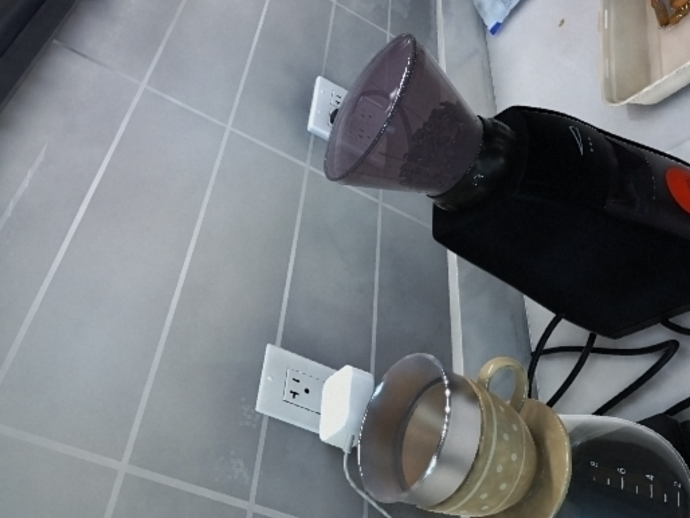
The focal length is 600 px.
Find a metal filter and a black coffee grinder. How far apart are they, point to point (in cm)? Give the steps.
Metal filter: pixel (435, 442), depth: about 47.3 cm
Black coffee grinder: pixel (567, 247), depth: about 49.9 cm
Offset across the image: about 19.5 cm
Depth offset = 49.9 - 47.3 = 2.6 cm
Distance = sqrt(offset across the image^2 + depth offset^2) = sqrt(19.5^2 + 2.6^2) = 19.7 cm
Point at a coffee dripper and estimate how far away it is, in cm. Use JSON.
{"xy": [500, 503], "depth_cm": 41.1}
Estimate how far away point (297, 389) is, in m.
0.54
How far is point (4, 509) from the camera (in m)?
0.39
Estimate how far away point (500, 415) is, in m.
0.41
